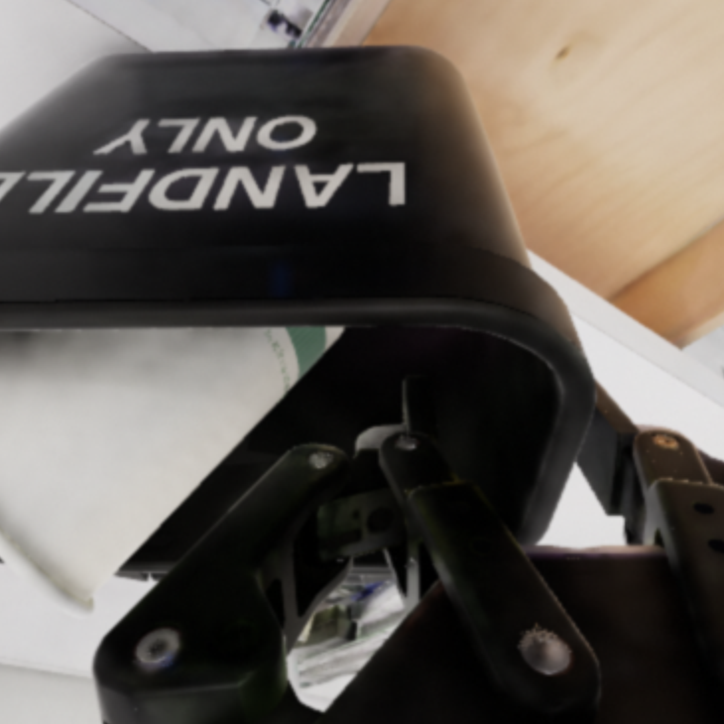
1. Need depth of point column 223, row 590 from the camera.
8.6 cm
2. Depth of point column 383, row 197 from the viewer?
12.7 cm
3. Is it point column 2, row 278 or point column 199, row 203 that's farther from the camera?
Point column 199, row 203
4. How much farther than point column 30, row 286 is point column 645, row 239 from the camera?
36.3 cm
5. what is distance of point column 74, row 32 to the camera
21.7 cm
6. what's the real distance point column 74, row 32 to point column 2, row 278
16.7 cm
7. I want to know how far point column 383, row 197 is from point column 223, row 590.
8.6 cm
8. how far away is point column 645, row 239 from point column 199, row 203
45.0 cm
